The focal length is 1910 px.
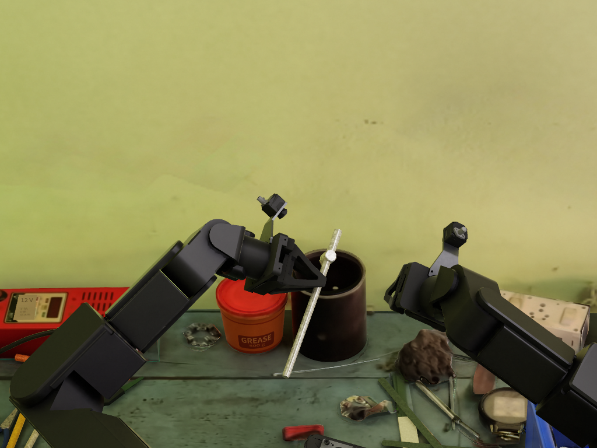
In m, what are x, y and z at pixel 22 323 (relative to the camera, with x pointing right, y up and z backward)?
(-0.451, -0.162, -3.115)

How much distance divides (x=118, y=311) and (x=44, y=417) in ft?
0.60

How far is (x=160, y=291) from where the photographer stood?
2677 mm

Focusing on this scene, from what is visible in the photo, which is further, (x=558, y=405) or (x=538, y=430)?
(x=538, y=430)

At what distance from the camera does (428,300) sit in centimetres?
254.4

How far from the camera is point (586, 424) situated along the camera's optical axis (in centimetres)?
242.1

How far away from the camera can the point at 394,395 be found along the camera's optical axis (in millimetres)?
3023

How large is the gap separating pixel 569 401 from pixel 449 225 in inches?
12.79

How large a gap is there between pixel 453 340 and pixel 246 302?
69.6cm

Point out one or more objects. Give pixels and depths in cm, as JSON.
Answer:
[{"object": "orange grease tub", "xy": [238, 335], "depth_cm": 310.7}]

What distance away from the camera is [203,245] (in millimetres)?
2699

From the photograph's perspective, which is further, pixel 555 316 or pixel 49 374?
pixel 555 316

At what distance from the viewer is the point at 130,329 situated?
2.67 m

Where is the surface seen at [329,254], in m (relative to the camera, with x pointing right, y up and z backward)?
(0.045, -0.044, -2.807)

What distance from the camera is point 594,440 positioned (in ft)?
8.10

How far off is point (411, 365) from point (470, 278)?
586mm

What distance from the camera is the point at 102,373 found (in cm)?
265.8

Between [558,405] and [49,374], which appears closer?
[558,405]
